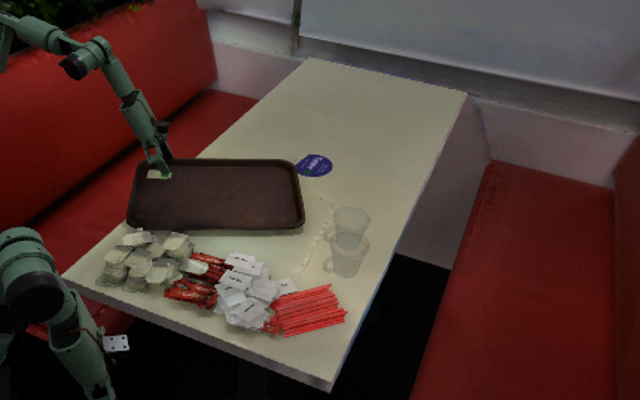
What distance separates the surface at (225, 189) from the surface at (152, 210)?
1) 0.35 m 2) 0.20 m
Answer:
2) 0.20 m
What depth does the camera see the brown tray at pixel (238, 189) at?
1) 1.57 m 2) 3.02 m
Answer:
1) 1.57 m
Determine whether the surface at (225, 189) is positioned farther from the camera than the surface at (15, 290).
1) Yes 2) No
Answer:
1) Yes
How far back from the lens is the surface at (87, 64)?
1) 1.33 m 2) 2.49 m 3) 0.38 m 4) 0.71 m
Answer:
1) 1.33 m
